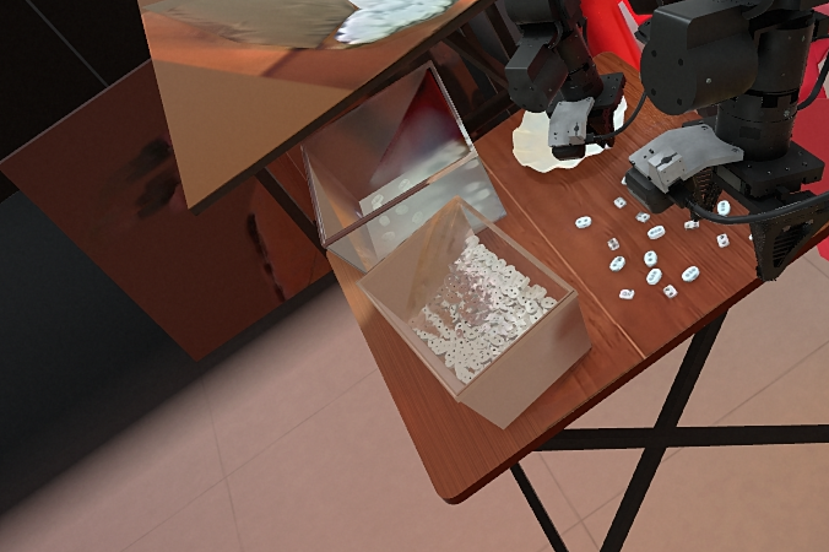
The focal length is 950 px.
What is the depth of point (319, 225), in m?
1.380
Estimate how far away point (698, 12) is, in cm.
62.9
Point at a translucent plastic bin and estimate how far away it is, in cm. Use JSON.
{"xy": [514, 388], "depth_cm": 112.9}
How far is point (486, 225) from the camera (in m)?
1.266
